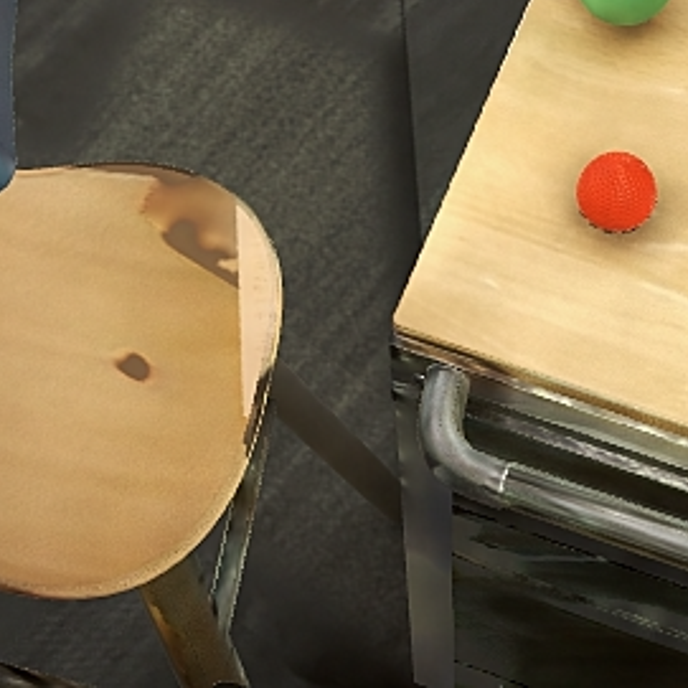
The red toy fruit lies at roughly 1.2 m from the camera.
